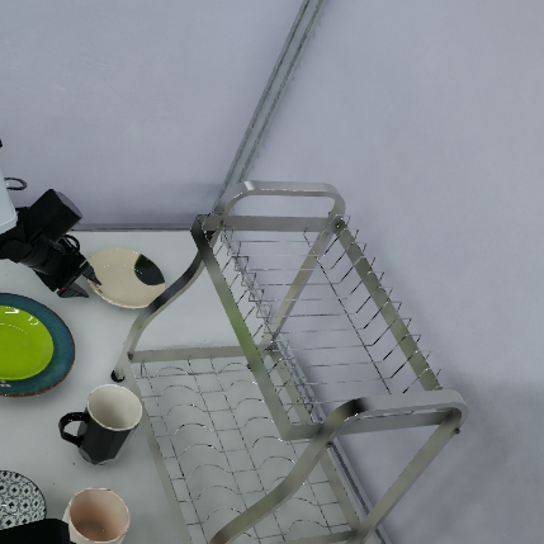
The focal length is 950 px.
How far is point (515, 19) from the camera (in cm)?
126.6
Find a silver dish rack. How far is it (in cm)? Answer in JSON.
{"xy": [346, 424], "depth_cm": 110.8}
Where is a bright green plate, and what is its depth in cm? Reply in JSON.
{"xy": [15, 332], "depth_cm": 154.3}
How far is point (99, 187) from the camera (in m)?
1.807
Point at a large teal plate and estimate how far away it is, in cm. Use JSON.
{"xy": [55, 370], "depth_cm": 150.8}
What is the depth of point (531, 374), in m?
1.266
